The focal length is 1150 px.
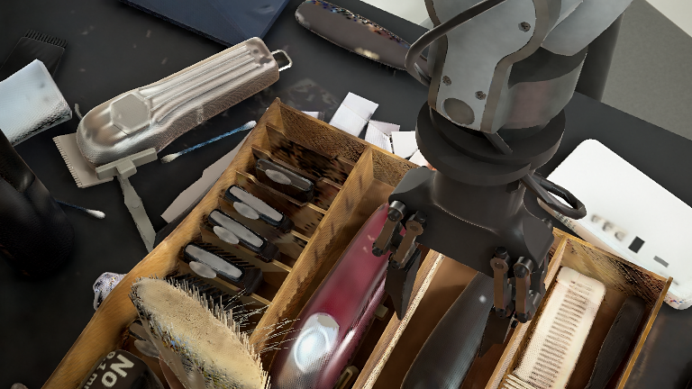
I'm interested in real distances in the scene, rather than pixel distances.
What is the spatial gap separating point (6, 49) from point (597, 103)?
0.493 metres

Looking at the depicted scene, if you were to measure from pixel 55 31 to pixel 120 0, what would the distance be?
0.199ft

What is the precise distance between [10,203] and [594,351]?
0.421 metres

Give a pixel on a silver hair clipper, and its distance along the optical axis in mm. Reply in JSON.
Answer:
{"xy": [146, 131], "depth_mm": 873}

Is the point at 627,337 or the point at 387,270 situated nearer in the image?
the point at 387,270

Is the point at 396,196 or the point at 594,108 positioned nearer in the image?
the point at 396,196

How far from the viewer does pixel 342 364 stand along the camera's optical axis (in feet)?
2.575

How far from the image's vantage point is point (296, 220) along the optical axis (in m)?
0.863

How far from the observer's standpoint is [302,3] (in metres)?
0.972

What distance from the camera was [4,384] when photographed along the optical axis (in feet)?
2.745

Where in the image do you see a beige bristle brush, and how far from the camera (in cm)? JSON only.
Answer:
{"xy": [187, 344], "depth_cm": 62.8}

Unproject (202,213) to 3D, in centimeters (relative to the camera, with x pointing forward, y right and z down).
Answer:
(82.2, -10.3, 1.4)

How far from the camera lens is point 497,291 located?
2.116ft

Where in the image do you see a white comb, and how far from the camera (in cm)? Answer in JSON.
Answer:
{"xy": [543, 347], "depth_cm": 81.5}

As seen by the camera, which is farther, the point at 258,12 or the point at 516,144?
the point at 258,12

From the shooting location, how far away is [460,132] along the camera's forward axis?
568mm

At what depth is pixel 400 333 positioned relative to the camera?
2.707 feet

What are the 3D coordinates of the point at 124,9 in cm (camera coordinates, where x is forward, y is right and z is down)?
(98.1, -18.9, -15.8)

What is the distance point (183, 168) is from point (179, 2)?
155mm

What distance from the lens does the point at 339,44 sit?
3.078ft
